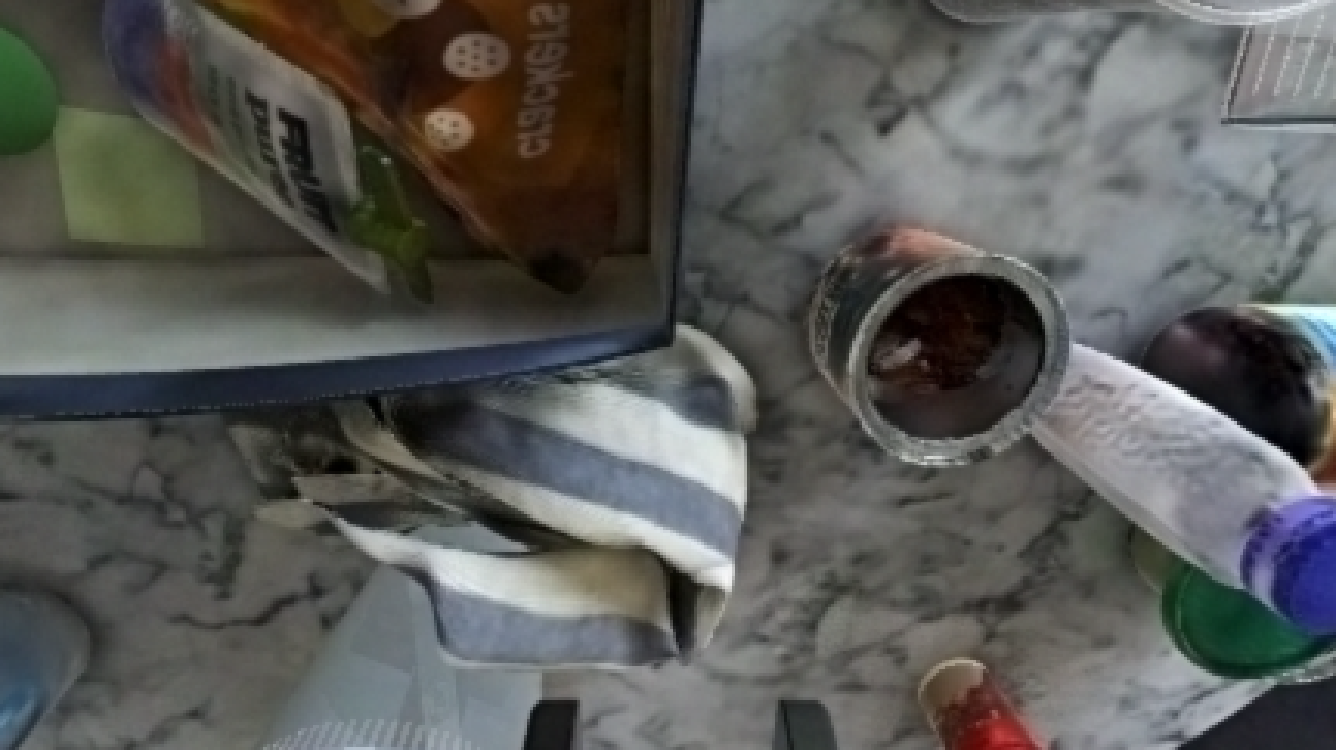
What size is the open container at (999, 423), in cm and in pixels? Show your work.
Real size: about 8.6 cm
Edges: (896, 458), (967, 245)
Size in the image = sqrt((967 - 896)^2 + (458 - 245)^2) = 225 px
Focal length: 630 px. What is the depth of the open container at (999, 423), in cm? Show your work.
Depth = focal length * real size / size in the image = 630 * 8.6 / 225 = 24.1 cm
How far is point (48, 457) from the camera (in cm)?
28.9
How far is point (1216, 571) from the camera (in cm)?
21.7
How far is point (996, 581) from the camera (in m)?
0.350
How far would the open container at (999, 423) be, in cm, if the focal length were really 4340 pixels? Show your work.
Depth = focal length * real size / size in the image = 4340 * 8.6 / 225 = 165.9 cm
